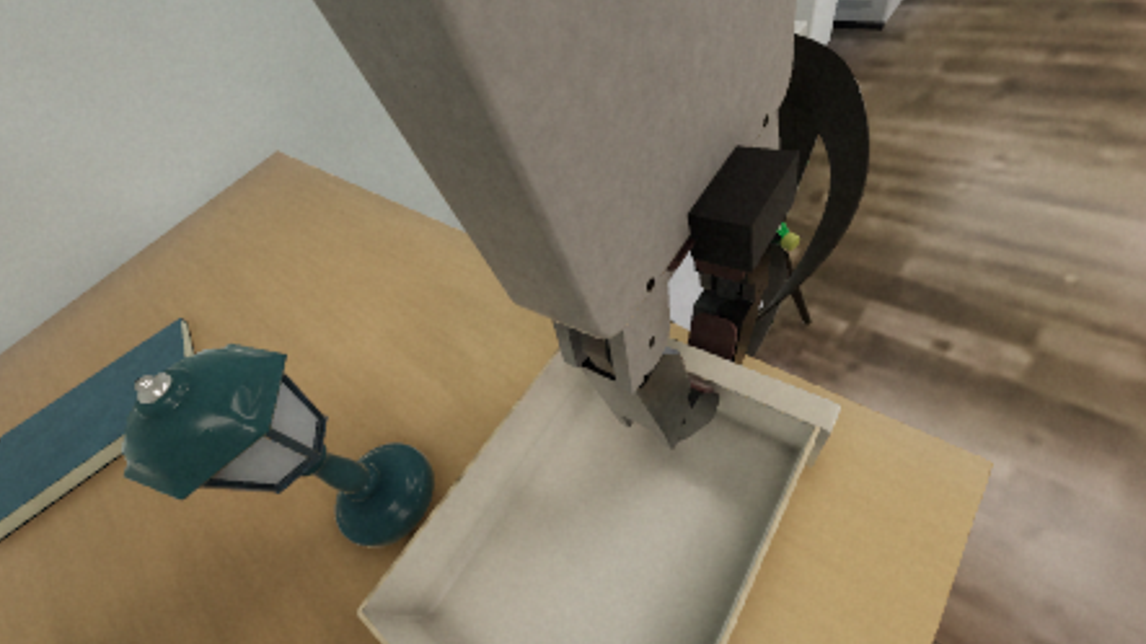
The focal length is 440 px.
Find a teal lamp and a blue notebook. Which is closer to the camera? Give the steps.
Teal lamp: at (200, 407), depth ≈ 20.2 cm
Blue notebook: at (97, 430), depth ≈ 45.3 cm
Comparison: 20.2 < 45.3
Closer: teal lamp
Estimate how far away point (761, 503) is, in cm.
27.6
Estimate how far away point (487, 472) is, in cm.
28.9
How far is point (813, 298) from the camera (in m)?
1.221
